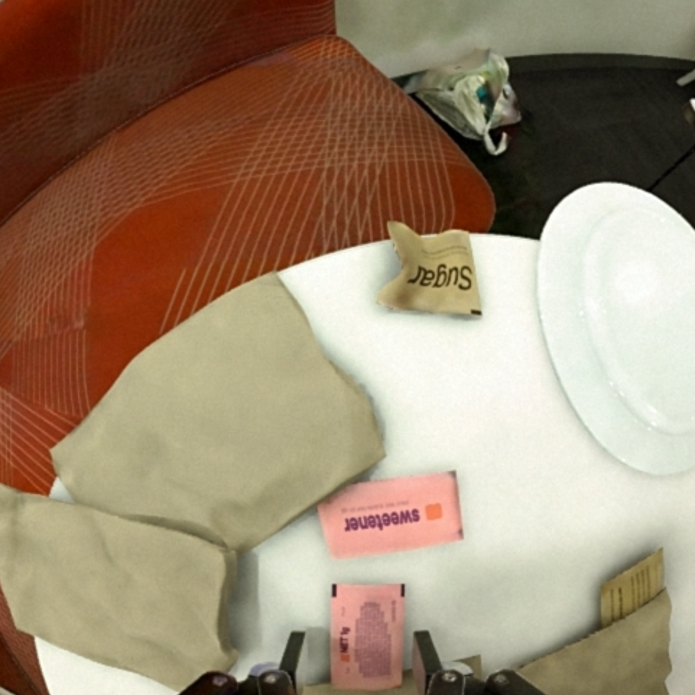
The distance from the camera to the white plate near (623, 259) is seventeen centimetres.
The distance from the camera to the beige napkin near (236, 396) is sixteen centimetres.
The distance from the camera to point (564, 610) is fifteen centimetres.
